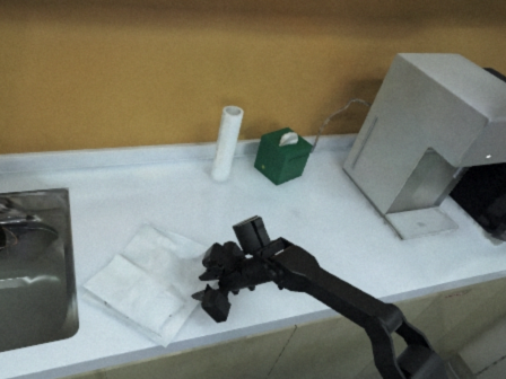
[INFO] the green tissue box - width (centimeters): 17
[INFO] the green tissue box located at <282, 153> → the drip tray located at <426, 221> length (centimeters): 47
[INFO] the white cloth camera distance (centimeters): 81
